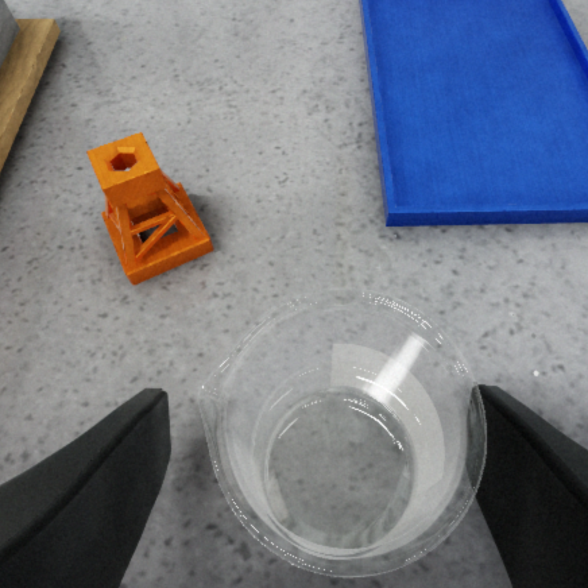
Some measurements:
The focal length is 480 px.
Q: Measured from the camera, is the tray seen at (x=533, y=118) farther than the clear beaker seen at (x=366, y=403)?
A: yes
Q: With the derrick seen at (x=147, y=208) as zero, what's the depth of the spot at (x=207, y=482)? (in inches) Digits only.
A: -1.4
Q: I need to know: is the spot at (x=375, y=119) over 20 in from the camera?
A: no
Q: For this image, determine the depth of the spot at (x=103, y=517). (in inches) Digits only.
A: 3.7
